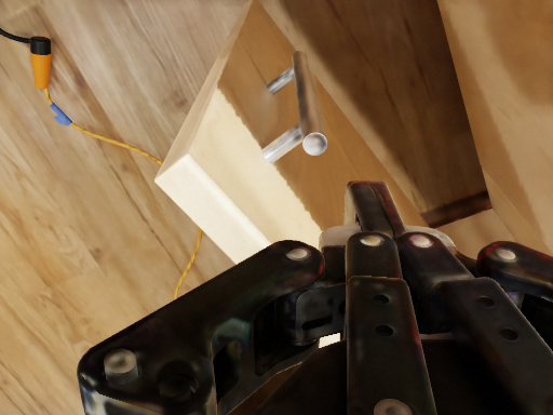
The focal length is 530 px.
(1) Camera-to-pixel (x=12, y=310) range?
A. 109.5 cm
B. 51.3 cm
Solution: A
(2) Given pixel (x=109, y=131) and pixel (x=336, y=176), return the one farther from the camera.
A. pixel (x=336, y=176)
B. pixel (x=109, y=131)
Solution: B
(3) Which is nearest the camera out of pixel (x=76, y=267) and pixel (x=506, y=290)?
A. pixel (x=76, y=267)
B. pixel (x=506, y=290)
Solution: B
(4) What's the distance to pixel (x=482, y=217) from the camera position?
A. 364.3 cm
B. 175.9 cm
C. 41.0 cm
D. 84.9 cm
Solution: D
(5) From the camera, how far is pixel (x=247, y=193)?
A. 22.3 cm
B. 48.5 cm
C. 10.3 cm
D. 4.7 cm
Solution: A
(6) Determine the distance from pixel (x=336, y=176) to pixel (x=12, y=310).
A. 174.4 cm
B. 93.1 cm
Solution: B
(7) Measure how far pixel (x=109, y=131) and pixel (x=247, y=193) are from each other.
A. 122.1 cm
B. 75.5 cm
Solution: B
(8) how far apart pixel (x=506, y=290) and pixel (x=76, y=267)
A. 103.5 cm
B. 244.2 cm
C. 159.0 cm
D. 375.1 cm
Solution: A
